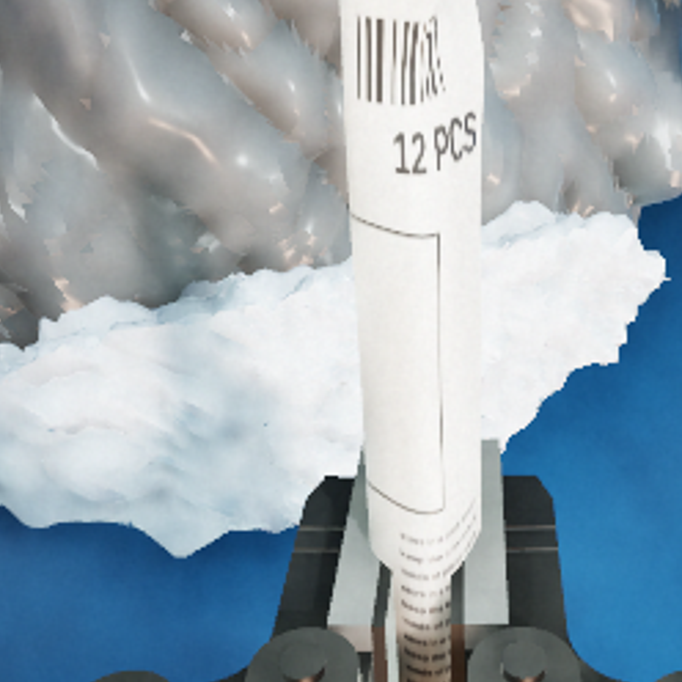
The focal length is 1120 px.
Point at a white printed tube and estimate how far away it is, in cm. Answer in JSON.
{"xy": [419, 496], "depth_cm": 12.7}
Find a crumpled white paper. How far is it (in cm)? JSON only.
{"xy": [138, 416], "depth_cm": 28.8}
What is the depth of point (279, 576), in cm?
32.9
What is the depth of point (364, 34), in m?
0.105
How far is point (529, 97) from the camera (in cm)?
31.6
